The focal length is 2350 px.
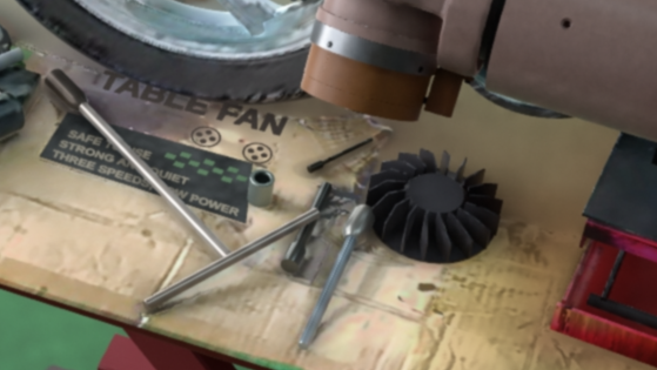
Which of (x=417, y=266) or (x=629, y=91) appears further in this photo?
(x=417, y=266)

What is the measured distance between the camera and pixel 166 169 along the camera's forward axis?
7.219ft

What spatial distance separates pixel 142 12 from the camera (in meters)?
2.25

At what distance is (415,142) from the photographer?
226.6cm

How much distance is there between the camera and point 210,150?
7.301 ft

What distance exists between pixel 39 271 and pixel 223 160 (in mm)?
227

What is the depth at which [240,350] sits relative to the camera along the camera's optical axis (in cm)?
205.3

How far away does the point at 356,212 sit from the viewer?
215.7 cm

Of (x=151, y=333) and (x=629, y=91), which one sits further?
(x=151, y=333)

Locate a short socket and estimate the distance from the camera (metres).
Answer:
[259, 183], 2.161 metres

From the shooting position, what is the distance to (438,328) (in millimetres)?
2098

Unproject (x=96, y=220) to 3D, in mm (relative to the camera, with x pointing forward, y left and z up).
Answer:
(2144, 211, -32)

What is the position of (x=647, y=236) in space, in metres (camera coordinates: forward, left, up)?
(2.003, -0.272, -0.044)

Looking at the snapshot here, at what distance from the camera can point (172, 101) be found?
226.7 centimetres

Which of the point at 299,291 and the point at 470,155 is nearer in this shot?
the point at 299,291

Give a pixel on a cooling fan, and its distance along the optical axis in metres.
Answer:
[416, 208], 2.153 metres

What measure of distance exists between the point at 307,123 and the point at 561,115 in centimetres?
30.6

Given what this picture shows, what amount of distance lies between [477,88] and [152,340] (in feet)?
1.50

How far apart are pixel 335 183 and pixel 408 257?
4.42 inches
